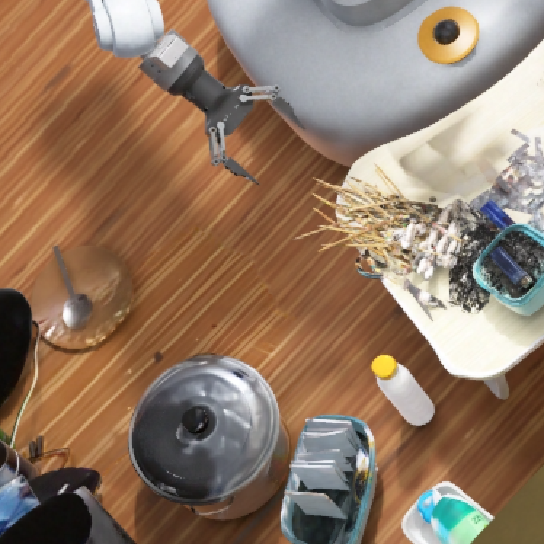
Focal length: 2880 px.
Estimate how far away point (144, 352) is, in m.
4.654
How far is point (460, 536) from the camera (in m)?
4.258
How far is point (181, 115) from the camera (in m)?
4.804
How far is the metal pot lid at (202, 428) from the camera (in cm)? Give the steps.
Real size ≈ 23.3 cm
Edges: (168, 498), (235, 363)
Size in the image = √((235 − 168)² + (498 − 363)²) = 151 px
Distance = focal length × real size / size in the image = 2880 × 23.3 / 151 = 444.4 cm
